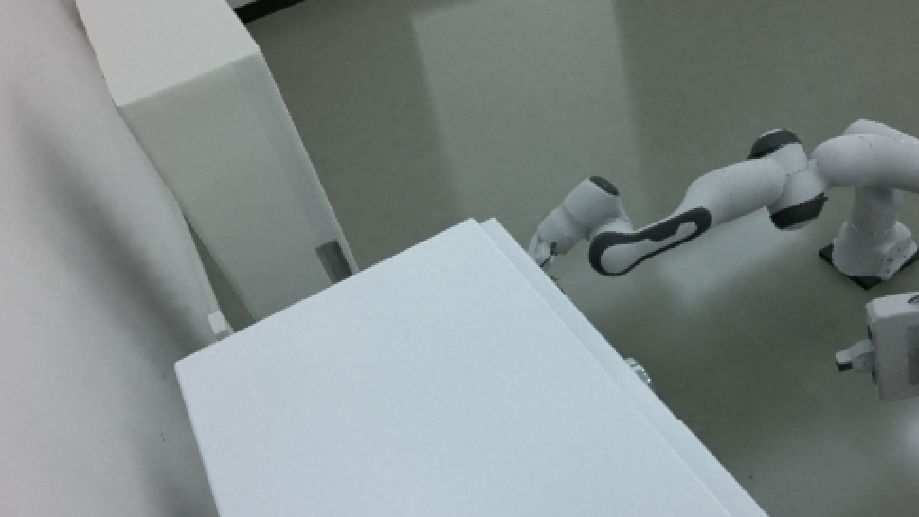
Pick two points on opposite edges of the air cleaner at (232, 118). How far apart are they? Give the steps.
Real size ≈ 19.5 cm
Edge pixels: (149, 159), (280, 95)
Size in pixels = √((280 - 149)² + (159 - 95)²) = 146 px
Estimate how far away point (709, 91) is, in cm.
253.7
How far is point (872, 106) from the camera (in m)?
2.343
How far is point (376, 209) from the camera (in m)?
2.405
